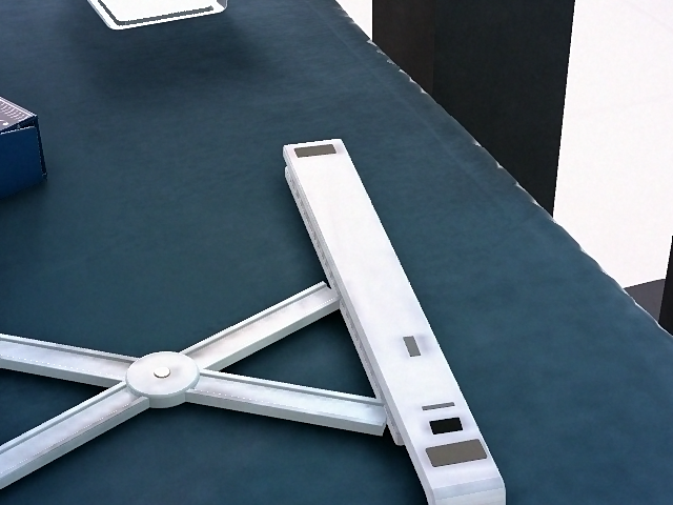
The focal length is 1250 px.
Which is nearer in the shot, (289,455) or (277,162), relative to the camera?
(289,455)

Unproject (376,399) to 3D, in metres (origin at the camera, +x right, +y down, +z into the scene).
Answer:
(0.016, 0.058, 0.497)

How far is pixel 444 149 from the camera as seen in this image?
690 mm

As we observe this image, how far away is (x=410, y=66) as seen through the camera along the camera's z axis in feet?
3.807

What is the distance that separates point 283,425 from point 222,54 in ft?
1.202

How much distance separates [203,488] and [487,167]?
0.279m

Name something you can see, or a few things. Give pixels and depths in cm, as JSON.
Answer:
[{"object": "white folding laptop stand", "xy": [373, 327], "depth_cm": 51.7}]

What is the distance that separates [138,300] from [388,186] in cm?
15.6

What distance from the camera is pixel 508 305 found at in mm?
564

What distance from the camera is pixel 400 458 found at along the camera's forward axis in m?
0.479

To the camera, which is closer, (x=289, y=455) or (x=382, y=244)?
(x=289, y=455)

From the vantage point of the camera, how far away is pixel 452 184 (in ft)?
2.155

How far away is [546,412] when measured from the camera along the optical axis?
19.72 inches

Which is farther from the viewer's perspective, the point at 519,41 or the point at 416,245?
the point at 519,41

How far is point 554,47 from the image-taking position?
115.1 cm

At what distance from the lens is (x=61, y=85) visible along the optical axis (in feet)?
2.501

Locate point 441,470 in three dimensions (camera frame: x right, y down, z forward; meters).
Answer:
(0.037, 0.077, 0.444)

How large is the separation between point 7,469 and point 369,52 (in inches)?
16.63
